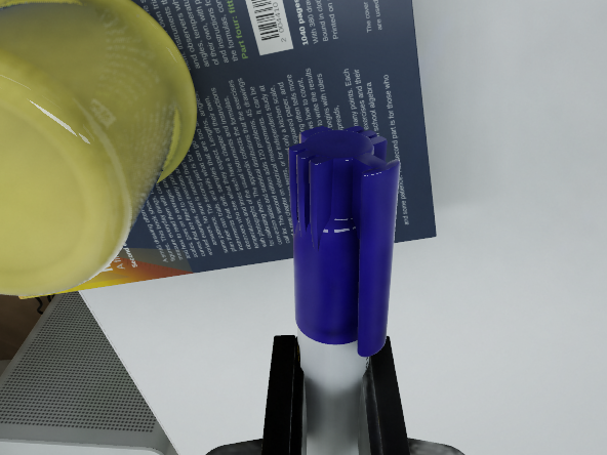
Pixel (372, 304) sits 8.6 cm from the camera.
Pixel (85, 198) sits 15.8 cm from the camera.
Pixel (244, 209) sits 25.7 cm from the camera.
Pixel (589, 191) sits 29.3 cm from the camera.
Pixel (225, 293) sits 35.0 cm from the camera.
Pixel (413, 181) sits 24.3 cm from the camera.
